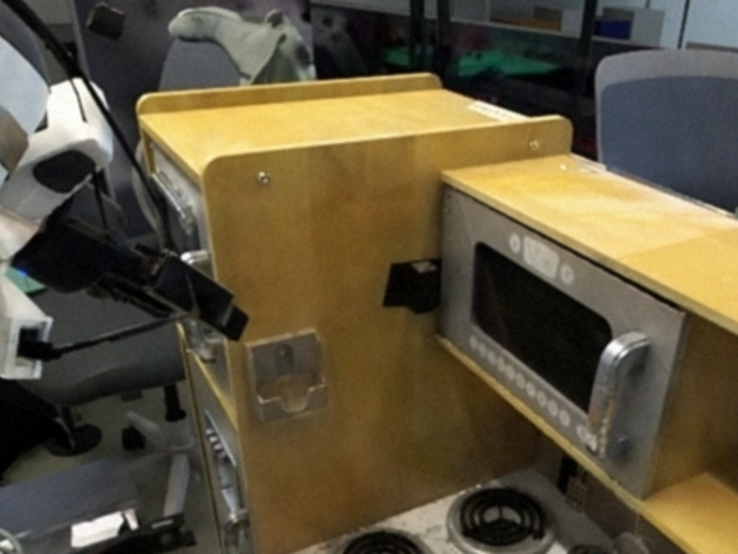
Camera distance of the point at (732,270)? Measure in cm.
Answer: 48.8 centimetres
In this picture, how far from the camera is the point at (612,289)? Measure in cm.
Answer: 51.6 centimetres
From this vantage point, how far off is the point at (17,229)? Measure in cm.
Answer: 45.2 centimetres
